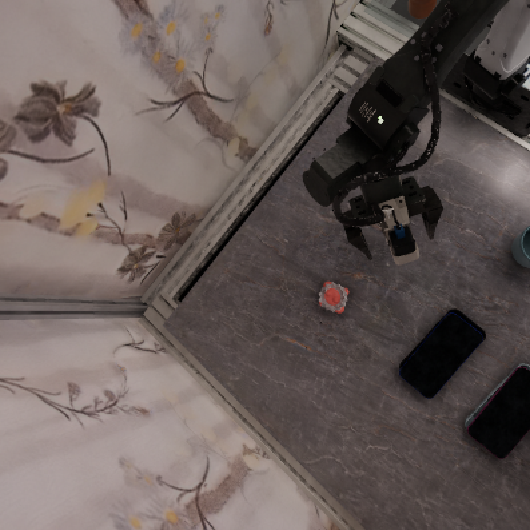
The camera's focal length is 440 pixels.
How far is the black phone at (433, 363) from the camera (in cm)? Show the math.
Physical span ~ 14.6 cm
Opposite edges: (413, 387), (468, 323)
Span in the image = sqrt((468 - 413)**2 + (387 - 323)**2) = 84 px
Distance = focal length * physical span / span in the image = 440 * 14.6 / 84 = 76.5 cm
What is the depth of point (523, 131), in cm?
77.6
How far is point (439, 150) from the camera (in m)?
0.83
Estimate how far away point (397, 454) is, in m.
0.79
